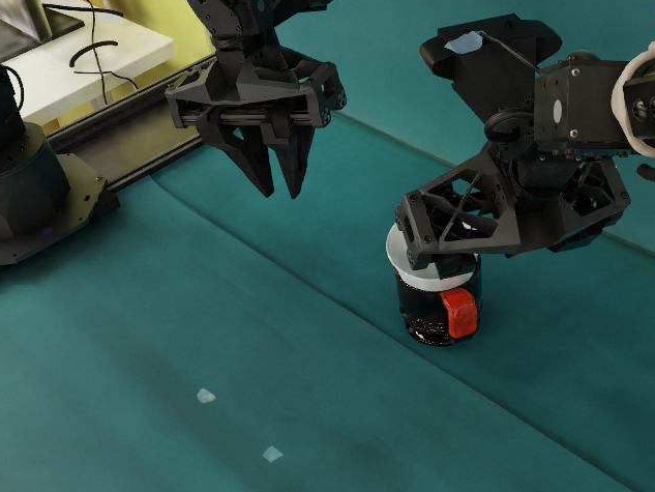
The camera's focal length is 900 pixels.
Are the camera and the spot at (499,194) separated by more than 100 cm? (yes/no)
no
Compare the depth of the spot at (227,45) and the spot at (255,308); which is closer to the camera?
the spot at (227,45)
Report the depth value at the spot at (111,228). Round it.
approx. 99 cm
